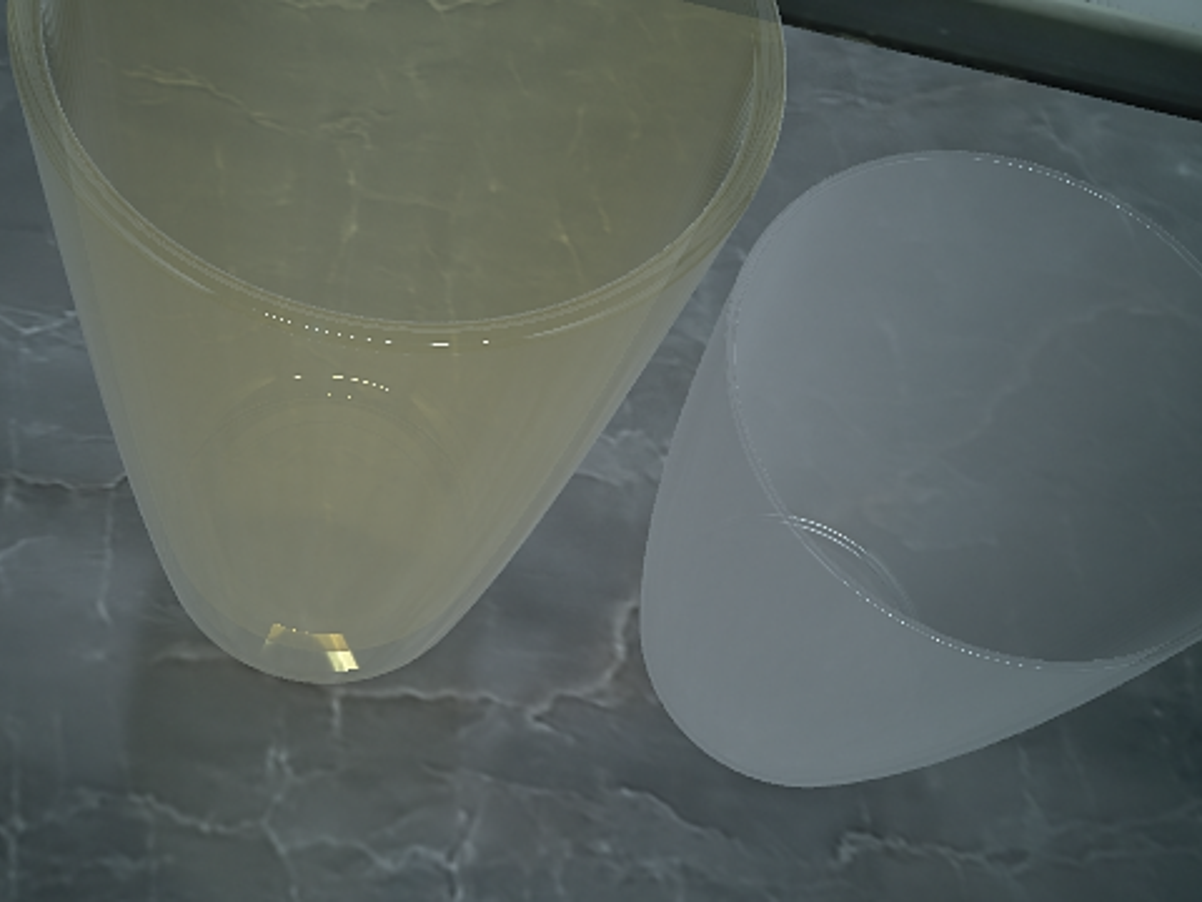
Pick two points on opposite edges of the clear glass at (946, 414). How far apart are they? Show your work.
Real size ≈ 8.5 cm
Edges: (946, 150), (946, 759)
Size in the image = 759 - 150 = 609 px
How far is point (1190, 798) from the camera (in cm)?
30.2
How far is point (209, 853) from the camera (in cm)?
27.4
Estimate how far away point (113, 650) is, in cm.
28.8
